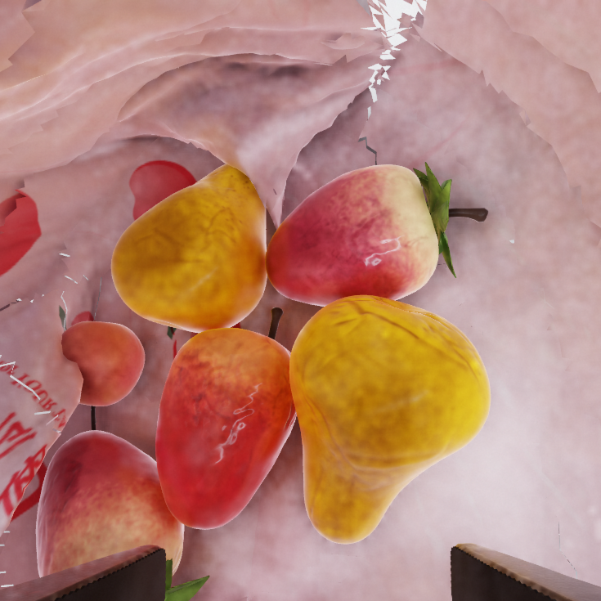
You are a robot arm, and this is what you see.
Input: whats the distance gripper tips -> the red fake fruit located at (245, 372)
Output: 62 mm
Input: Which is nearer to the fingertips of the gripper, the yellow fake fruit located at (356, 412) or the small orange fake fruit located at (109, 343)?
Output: the yellow fake fruit
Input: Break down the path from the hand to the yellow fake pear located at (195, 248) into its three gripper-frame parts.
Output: left 43 mm, up 83 mm, forward 53 mm
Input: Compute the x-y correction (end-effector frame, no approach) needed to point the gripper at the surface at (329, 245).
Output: right 7 mm, up 83 mm
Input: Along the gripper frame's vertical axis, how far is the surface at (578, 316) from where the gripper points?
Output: up 57 mm
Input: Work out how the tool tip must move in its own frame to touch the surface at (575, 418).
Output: right 90 mm, up 23 mm, forward 43 mm
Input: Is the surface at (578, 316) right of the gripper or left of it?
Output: right
